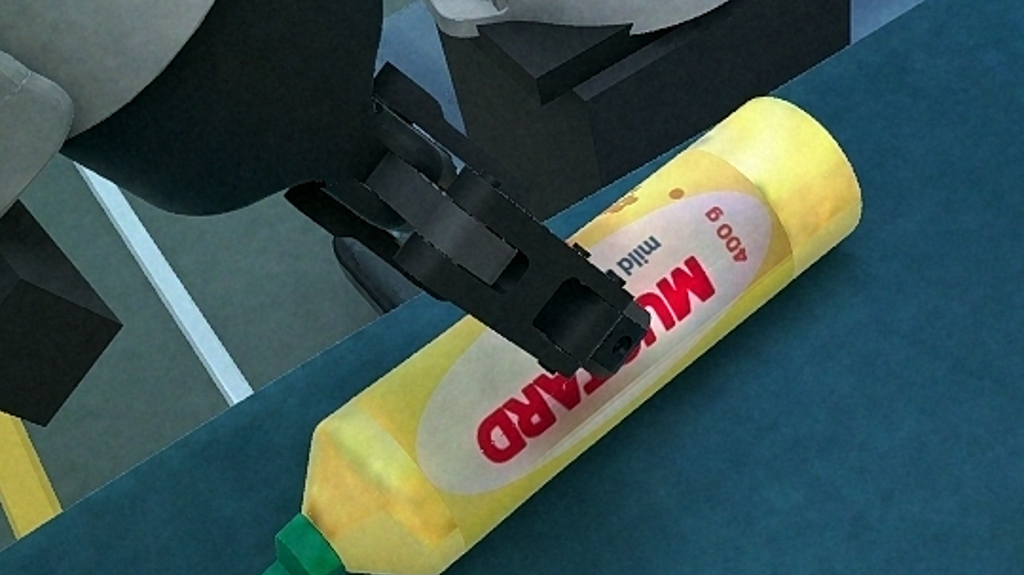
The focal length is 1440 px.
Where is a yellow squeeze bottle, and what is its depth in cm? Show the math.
Pixel: (509, 437)
Endpoints: (326, 540), (833, 138)
Size in the image = √((833 − 326)² + (540 − 138)²) = 647 px
True size ≈ 20.6 cm
Distance = focal length × true size ÷ size in the image = 1440 × 20.6 ÷ 647 = 45.8 cm
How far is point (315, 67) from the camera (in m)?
0.284
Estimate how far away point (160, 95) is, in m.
0.267
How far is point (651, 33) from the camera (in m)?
0.598
